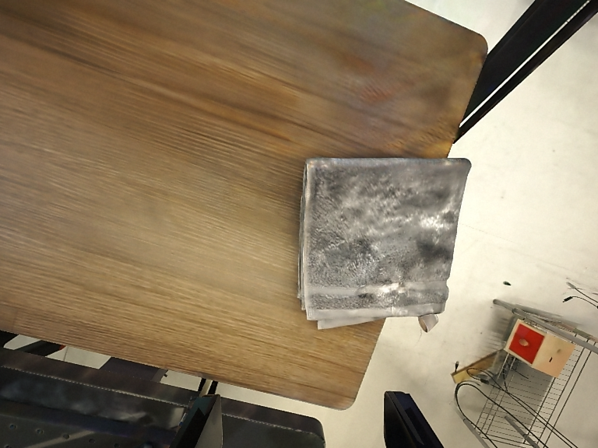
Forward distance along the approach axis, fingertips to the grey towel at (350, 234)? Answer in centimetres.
14 cm
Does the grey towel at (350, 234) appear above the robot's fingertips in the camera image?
yes
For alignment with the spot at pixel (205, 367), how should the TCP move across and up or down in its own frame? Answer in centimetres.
left by 11 cm, down by 10 cm
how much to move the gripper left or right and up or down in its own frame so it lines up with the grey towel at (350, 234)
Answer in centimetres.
right by 5 cm, up by 5 cm
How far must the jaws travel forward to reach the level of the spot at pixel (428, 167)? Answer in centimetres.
13 cm
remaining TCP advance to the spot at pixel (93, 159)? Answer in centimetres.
14 cm
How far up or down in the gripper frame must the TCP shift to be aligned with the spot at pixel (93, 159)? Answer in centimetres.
up by 12 cm
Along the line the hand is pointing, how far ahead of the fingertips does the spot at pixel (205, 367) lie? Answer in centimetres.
16 cm
